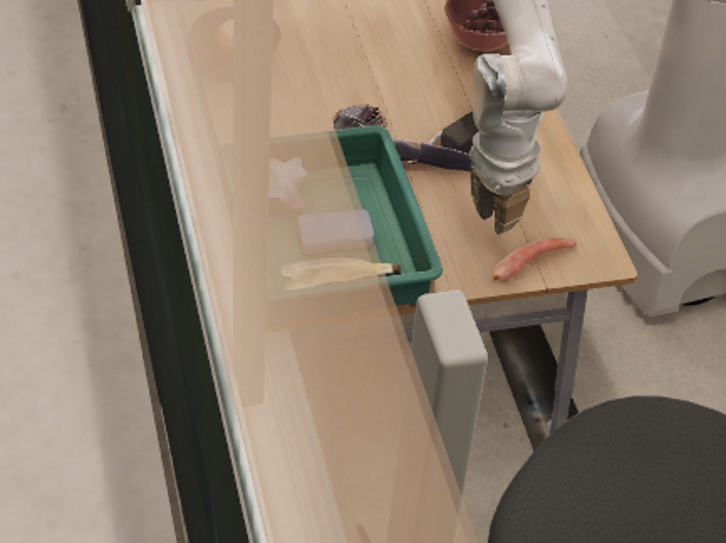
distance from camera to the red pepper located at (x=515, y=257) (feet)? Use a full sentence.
The estimated depth of the red pepper located at (x=515, y=257) from the camera is 7.5 feet.
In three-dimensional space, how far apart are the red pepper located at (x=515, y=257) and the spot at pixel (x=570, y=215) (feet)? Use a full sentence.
Measured in 3D, the distance from the red pepper located at (x=515, y=257) to the spot at pixel (x=570, y=215) is 0.5 feet.
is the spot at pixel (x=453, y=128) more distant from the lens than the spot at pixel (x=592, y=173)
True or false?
false
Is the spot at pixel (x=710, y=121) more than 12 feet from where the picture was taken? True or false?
false
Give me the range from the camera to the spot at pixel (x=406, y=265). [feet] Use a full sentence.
The picture puts the spot at pixel (x=406, y=265) at a depth of 7.5 feet.
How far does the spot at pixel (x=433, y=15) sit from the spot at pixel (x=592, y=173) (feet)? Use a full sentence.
In the real scene, the spot at pixel (x=592, y=173) and the spot at pixel (x=433, y=15) are separated by 1.5 feet, point to point.
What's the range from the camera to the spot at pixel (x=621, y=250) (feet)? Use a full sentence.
The distance between the lens and the spot at pixel (x=621, y=250) is 7.7 feet.
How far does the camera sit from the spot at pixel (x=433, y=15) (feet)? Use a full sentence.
Relative to the camera, the spot at pixel (x=433, y=15) sits at a depth of 9.0 feet.
